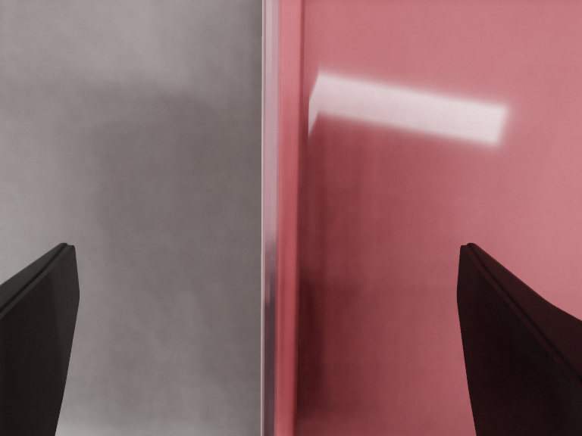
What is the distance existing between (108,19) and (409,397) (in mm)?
154

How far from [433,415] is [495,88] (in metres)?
0.111

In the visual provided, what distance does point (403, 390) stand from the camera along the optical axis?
232 millimetres

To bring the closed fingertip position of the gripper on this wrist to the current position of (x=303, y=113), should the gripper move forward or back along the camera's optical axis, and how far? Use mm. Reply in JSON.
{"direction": "forward", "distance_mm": 70}

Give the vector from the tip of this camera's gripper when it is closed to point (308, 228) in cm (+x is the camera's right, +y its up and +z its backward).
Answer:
(1.0, 0.7, -8.1)

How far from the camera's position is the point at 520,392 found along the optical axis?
0.334 ft

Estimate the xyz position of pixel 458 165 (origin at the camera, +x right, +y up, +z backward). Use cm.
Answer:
(5.1, 1.6, -21.0)

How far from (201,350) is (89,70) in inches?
3.81

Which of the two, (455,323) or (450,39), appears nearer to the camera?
(450,39)

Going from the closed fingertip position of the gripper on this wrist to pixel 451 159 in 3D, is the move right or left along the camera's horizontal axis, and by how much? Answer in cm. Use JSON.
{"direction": "right", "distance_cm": 5.3}

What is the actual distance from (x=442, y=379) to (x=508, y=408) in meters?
0.128

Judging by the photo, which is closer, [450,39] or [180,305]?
[450,39]

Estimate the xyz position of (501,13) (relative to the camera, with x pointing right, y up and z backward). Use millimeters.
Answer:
(60, 59, -198)

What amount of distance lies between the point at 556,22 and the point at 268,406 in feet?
0.473

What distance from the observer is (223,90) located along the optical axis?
0.205 m

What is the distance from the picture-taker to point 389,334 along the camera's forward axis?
0.226 metres

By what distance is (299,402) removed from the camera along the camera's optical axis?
0.232 m

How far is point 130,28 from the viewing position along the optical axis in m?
0.200

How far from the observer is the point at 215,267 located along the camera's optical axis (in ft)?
0.726

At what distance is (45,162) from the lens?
21.1 cm

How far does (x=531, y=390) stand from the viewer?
98 mm

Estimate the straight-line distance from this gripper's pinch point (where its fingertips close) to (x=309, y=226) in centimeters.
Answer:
8.2

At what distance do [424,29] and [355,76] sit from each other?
0.024m

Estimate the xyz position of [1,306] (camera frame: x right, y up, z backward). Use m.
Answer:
(-0.044, -0.014, -0.104)
